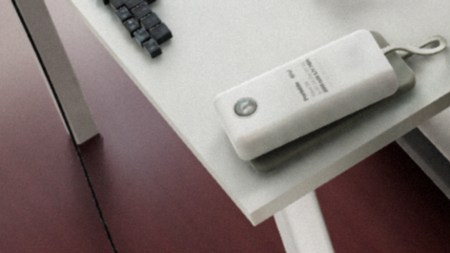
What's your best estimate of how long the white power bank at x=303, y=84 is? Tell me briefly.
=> around 0.15 m
